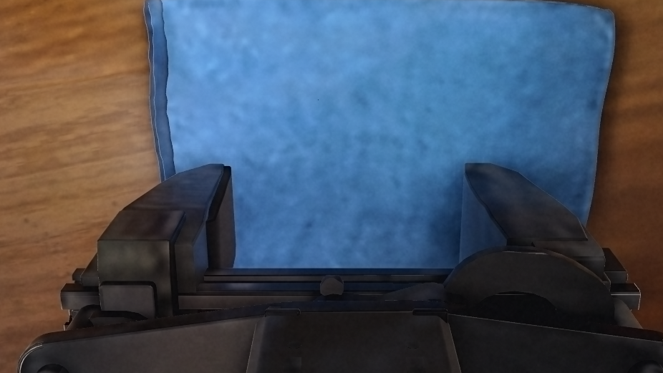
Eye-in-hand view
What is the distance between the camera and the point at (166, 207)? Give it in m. 0.147 m.
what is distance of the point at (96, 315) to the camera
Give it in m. Around 0.128 m.
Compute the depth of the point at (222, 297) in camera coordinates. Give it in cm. Its depth is about 13.6 cm.
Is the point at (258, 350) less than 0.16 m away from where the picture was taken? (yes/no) yes
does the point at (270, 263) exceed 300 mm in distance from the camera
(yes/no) no
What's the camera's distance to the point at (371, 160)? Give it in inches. Its depth is about 7.1 in.
